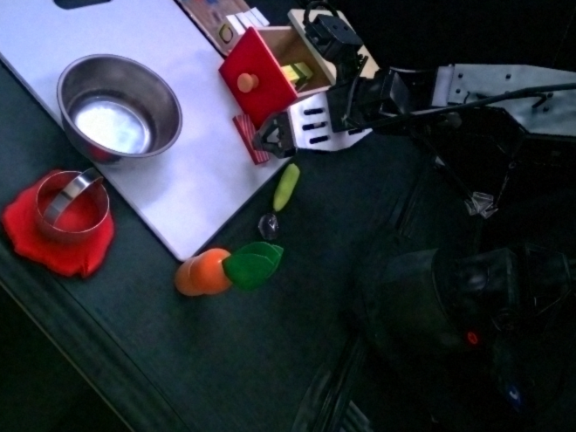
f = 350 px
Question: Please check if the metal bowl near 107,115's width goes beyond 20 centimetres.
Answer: no

